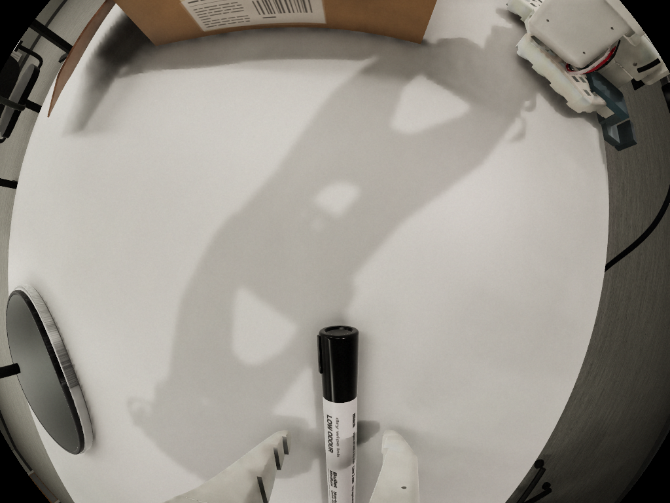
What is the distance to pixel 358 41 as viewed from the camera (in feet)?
0.368

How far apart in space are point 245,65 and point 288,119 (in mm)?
50

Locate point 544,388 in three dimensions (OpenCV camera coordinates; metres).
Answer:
(0.124, 0.081, 0.104)

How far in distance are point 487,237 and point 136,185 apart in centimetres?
18.9

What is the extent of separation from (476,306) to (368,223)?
64mm

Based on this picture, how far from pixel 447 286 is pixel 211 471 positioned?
18.3 cm

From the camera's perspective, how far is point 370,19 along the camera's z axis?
98mm

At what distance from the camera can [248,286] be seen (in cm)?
11.3

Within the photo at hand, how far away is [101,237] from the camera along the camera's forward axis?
0.391ft

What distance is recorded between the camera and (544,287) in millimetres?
106

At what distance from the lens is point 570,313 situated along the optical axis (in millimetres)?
104

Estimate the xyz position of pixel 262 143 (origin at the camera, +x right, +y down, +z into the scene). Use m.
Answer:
(-0.035, -0.051, 0.114)

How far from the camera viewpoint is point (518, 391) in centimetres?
10.6

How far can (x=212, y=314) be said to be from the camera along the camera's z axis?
114 millimetres
